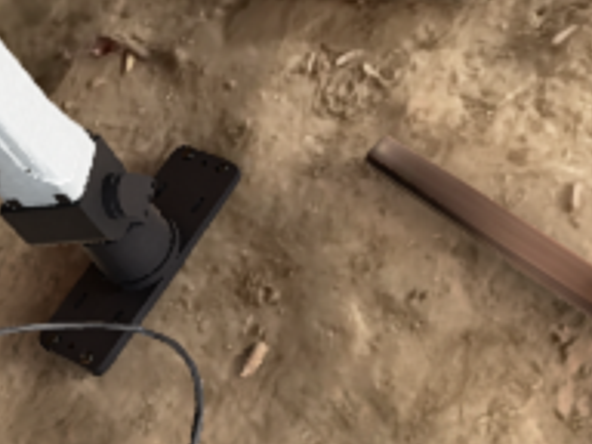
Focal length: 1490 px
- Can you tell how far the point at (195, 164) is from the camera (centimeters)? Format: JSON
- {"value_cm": 119.0}
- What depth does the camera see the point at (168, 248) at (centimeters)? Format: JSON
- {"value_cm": 113.9}
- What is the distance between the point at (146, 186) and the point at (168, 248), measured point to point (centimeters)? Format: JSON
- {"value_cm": 6.7}
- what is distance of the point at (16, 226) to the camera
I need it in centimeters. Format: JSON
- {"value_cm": 105.1}
